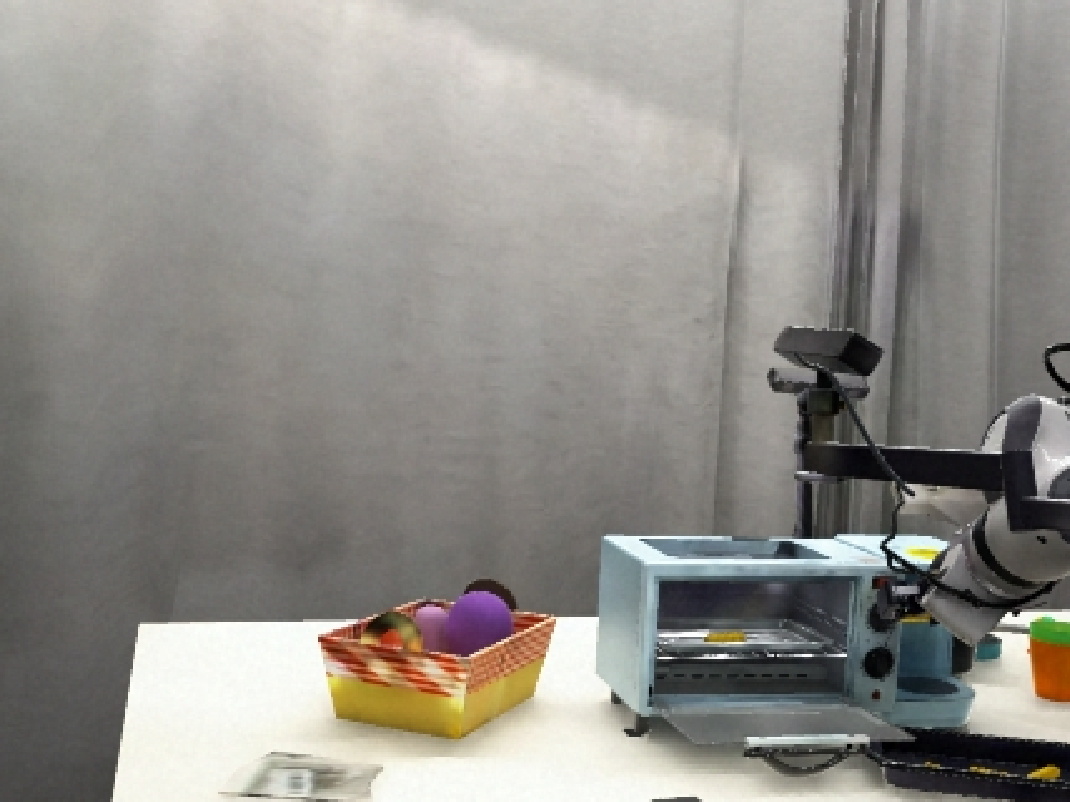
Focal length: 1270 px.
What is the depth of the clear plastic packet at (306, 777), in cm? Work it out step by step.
True span ~ 13.7 cm
Opposite edges: (233, 772), (370, 782)
Span in the image = sqrt((370 - 233)**2 + (782 - 772)**2) = 137 px
Depth = focal length * true span / span in the image = 1270 * 13.7 / 137 = 127.0 cm
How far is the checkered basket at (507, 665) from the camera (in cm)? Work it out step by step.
True span ~ 29.1 cm
Opposite edges: (333, 705), (553, 630)
Span in the image = sqrt((553 - 333)**2 + (705 - 630)**2) = 232 px
Depth = focal length * true span / span in the image = 1270 * 29.1 / 232 = 159.3 cm
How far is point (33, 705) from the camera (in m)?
2.323
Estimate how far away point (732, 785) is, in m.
1.295
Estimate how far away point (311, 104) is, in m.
2.359
